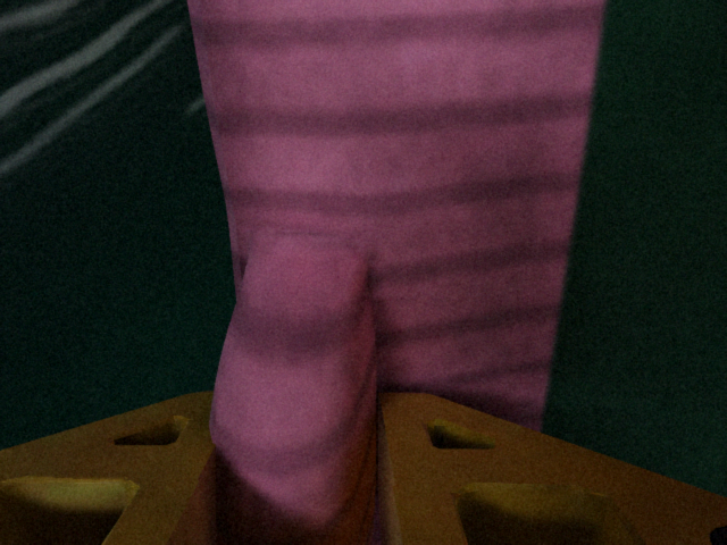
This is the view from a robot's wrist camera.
In camera coordinates, the spot at (x=715, y=31) has a depth of 0.070 m.
The spot at (x=158, y=33) has a depth from the camera of 0.165 m.
The spot at (x=469, y=84) sits 0.068 m from the camera.
The 3D distance between the spot at (x=158, y=33) and the spot at (x=654, y=8) comes to 0.118 m.
The additional distance from the camera to the spot at (x=27, y=286), beyond the spot at (x=16, y=458), is 0.090 m.
